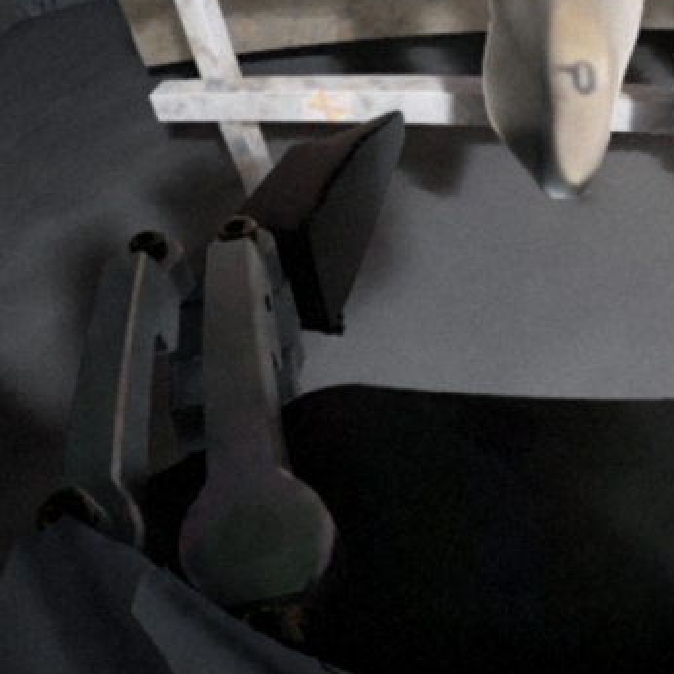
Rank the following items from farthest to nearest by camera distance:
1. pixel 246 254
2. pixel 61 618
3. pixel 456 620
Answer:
pixel 246 254, pixel 456 620, pixel 61 618

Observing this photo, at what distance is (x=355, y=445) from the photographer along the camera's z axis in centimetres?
4.8

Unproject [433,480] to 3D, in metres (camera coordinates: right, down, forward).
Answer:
(0.007, 0.012, 0.044)

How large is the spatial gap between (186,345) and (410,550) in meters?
0.050

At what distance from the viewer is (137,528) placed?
3.8cm

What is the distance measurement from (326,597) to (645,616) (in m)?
0.022

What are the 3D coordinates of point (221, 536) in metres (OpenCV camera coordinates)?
(-0.008, 0.014, 0.037)

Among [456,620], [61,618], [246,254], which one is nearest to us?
[61,618]

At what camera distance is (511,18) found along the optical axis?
0.179 m

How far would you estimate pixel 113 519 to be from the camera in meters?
0.038

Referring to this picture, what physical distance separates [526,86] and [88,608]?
0.715ft

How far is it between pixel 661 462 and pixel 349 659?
0.035 m

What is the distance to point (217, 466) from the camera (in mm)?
41

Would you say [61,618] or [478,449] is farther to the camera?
[478,449]

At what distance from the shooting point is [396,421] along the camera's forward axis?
49 millimetres

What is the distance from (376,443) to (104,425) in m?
0.023

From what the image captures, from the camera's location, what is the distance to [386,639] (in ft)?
0.117

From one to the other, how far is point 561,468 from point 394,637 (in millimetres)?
19

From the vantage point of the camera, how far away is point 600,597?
0.111ft

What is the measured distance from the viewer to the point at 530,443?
44 mm

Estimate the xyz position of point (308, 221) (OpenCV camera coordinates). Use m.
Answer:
(-0.004, -0.016, 0.077)

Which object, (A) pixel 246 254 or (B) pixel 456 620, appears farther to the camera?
(A) pixel 246 254
